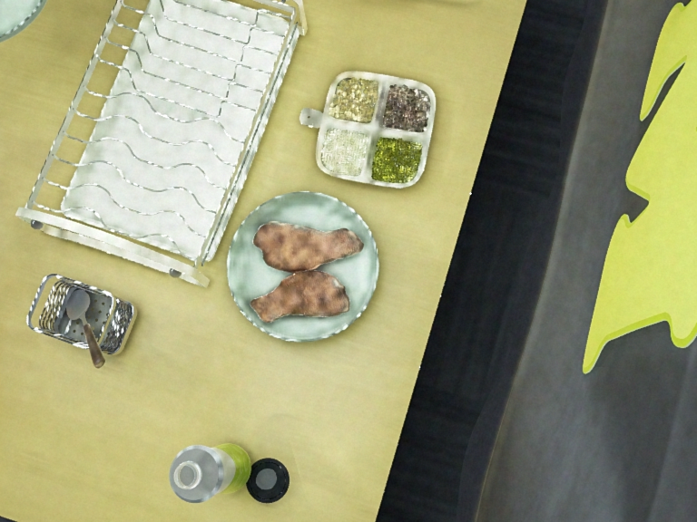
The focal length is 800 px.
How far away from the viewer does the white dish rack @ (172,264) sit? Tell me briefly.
The depth of the white dish rack @ (172,264) is 102.6 centimeters.
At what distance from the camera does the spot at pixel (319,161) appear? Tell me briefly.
The z-distance from the camera to the spot at pixel (319,161) is 113.8 centimeters.
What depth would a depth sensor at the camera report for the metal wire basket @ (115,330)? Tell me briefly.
From where the picture was taken, the metal wire basket @ (115,330) is about 107.1 centimeters away.
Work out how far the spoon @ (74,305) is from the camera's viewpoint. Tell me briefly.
The distance between the lens and the spoon @ (74,305) is 111.0 centimeters.
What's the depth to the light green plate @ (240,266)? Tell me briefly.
In camera coordinates, the light green plate @ (240,266) has a depth of 112.2 centimeters.
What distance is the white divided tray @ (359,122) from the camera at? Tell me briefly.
The camera is separated from the white divided tray @ (359,122) by 115.6 centimeters.
